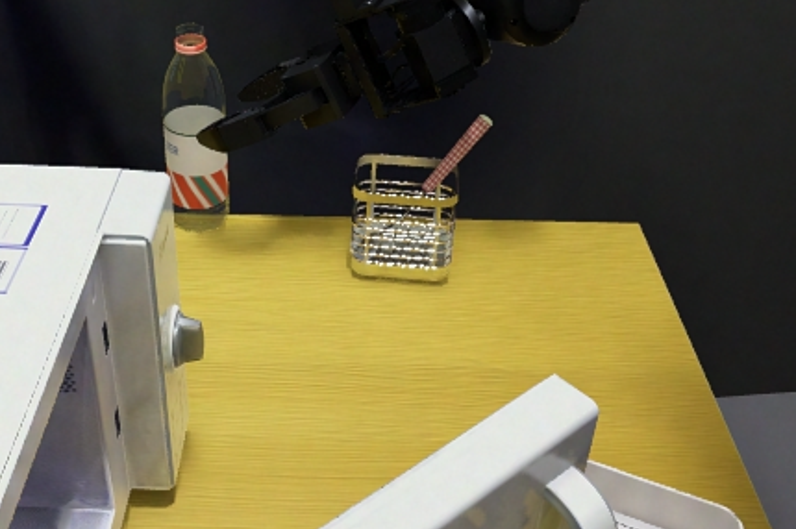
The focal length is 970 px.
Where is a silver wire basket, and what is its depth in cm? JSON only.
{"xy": [408, 252], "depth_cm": 99.3}
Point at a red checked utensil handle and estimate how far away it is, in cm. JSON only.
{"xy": [476, 130], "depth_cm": 95.6}
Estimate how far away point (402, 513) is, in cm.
43.3
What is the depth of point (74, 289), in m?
0.559
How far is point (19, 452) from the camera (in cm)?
45.7
